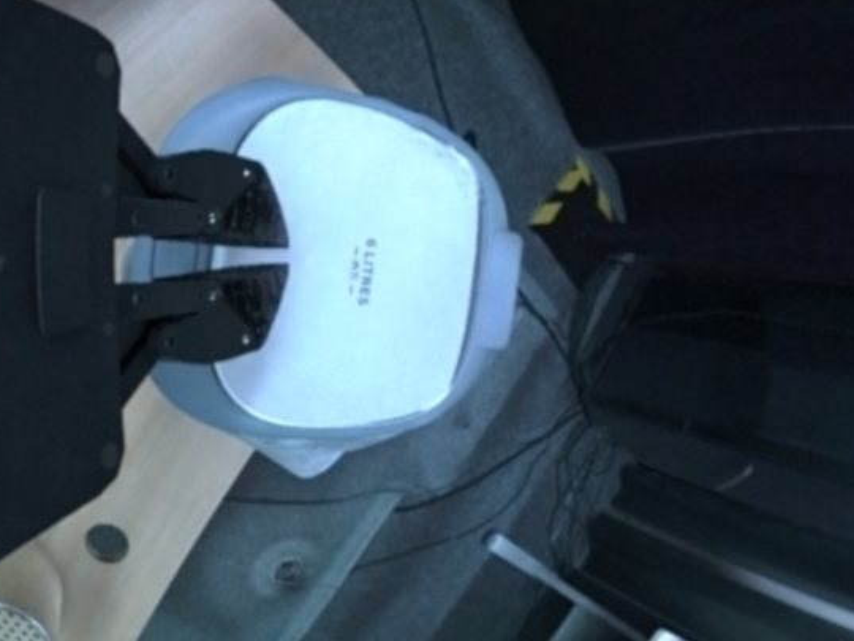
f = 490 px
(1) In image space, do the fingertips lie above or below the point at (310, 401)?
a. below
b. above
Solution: b
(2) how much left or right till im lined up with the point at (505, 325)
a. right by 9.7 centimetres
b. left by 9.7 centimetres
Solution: a
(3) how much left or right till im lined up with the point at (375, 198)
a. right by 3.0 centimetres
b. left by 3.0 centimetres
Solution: a
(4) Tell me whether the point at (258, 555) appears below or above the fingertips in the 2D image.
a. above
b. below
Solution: b
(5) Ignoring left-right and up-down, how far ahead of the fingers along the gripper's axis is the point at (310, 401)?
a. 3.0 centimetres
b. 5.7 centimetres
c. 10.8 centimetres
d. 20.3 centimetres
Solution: a
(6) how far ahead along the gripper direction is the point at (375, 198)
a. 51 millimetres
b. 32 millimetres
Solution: a
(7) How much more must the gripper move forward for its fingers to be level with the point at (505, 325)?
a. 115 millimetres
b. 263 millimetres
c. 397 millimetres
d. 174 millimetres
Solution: a
